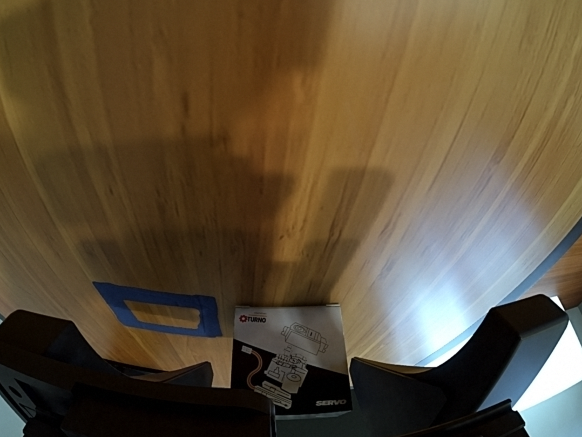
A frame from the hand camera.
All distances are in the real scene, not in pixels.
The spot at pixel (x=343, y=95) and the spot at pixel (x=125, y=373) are 358 millimeters apart.
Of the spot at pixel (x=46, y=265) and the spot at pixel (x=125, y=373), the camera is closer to the spot at pixel (x=46, y=265).
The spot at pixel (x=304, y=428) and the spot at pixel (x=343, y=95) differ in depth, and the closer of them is the spot at pixel (x=343, y=95).
